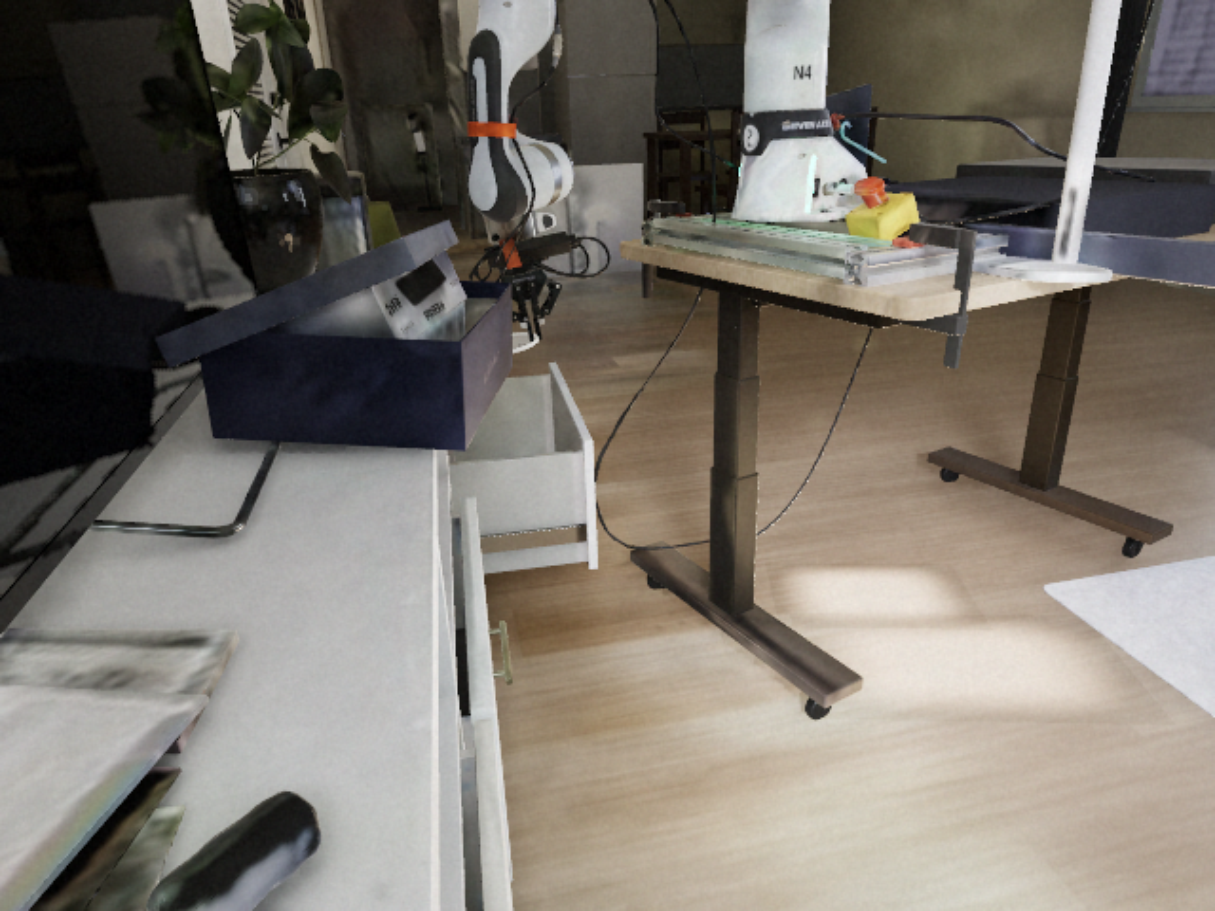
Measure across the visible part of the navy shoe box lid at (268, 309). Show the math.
Physical size ≈ 36.9 cm
Edges: (161, 353), (455, 234)
Apparent size = √((455 - 161)² + (353 - 234)²) = 317 px
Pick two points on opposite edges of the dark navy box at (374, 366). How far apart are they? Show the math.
Physical size ≈ 35.8 cm
Edges: (201, 366), (512, 366)
Apparent size = 512 - 201 = 311 px
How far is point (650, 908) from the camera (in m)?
1.025
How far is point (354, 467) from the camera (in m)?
0.805
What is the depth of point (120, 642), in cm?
53.1
